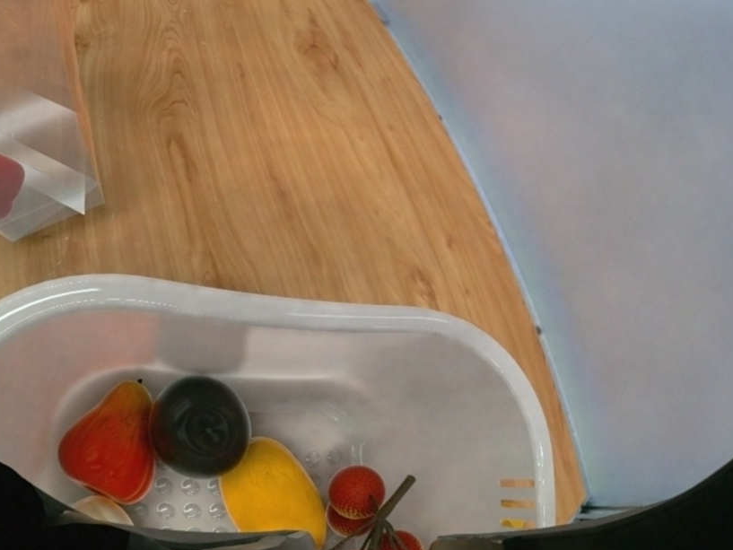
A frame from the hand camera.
dist the dark round fruit at (194, 414) to the point at (190, 148) ... 22.1 centimeters
z offset the point at (105, 60) from the point at (85, 283) ... 16.4 centimeters
the dark round fruit at (194, 414) depth estimate ... 18.0 centimeters
closer to camera (the point at (403, 222) vs the point at (49, 333)) ... the point at (49, 333)
camera-nearest of the point at (135, 301) and the point at (415, 353) ... the point at (135, 301)
point-to-point distance the point at (105, 60)–the point at (135, 301) ... 31.6 centimeters
Distance (the point at (415, 353), the point at (403, 222)) ... 21.0 centimeters
depth at the point at (190, 148) ... 29.0 centimeters
